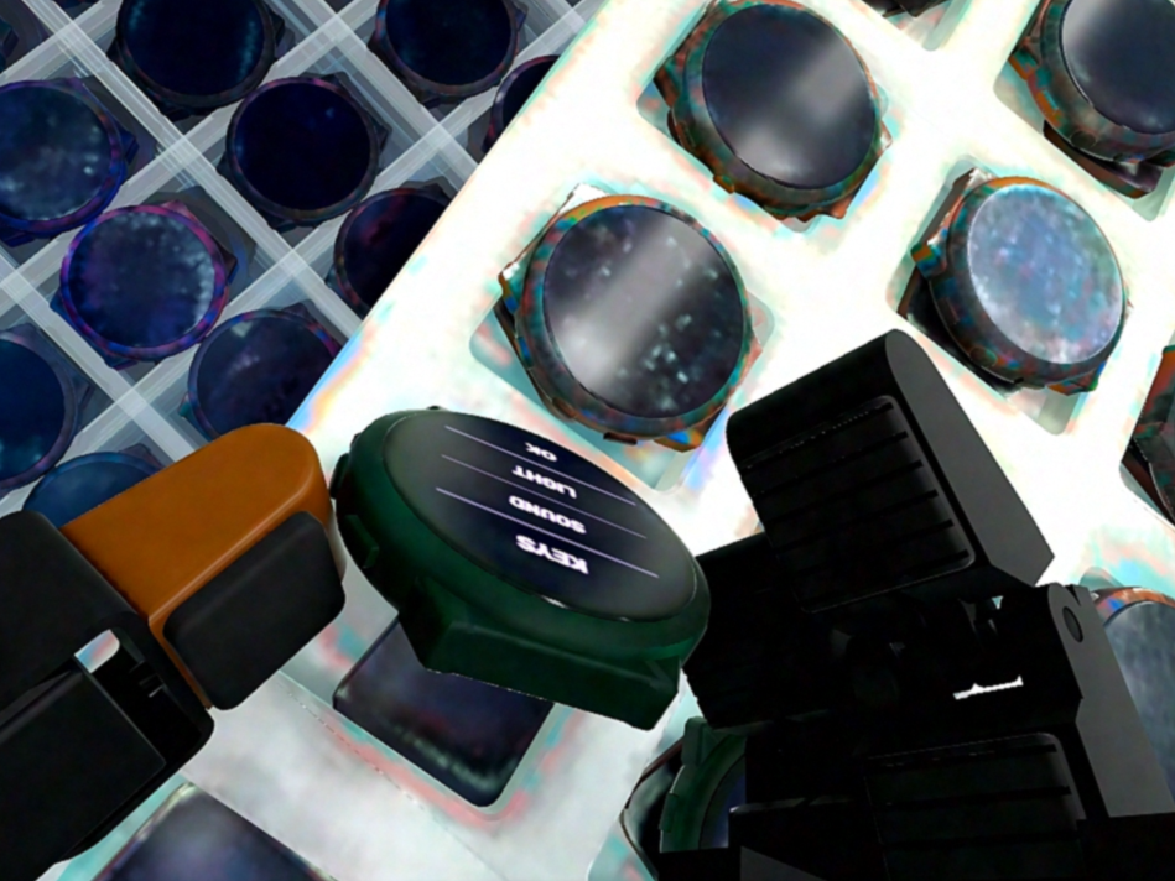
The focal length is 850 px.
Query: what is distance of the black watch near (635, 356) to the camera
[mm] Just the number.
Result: 178
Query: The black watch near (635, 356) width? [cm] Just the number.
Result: 5.5
